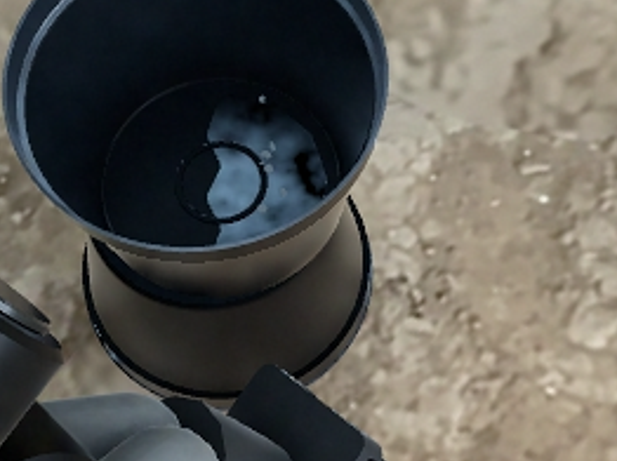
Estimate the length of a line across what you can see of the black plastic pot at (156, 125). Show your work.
Actual size ≈ 15.4 cm
Edges: (26, 10), (357, 176)
Size in pixels = √((357 - 26)² + (176 - 10)²) = 370 px
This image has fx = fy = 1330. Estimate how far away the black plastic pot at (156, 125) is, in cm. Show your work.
Distance = focal length × actual size / size in pixels = 1330 × 15.4 / 370 = 55.4 cm
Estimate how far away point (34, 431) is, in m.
0.41
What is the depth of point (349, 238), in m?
0.62
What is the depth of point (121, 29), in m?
0.56
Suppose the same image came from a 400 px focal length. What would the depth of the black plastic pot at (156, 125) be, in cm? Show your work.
Distance = focal length × actual size / size in pixels = 400 × 15.4 / 370 = 16.6 cm
